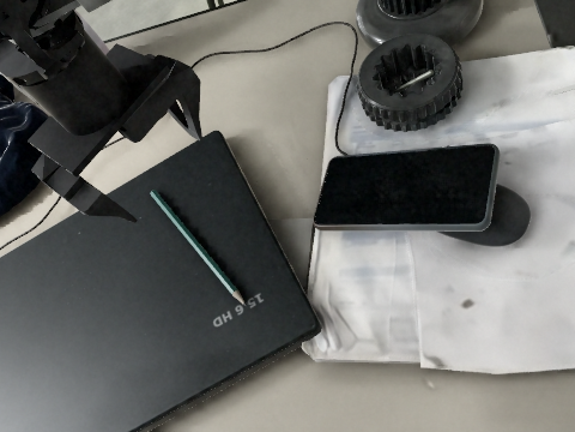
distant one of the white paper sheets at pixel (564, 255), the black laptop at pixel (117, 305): the black laptop
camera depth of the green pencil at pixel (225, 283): 53 cm
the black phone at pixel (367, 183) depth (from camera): 54 cm
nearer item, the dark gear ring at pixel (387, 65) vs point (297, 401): point (297, 401)
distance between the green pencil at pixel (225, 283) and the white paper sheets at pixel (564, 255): 28 cm
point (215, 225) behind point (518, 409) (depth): 14 cm
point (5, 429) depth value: 54 cm
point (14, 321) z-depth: 60 cm
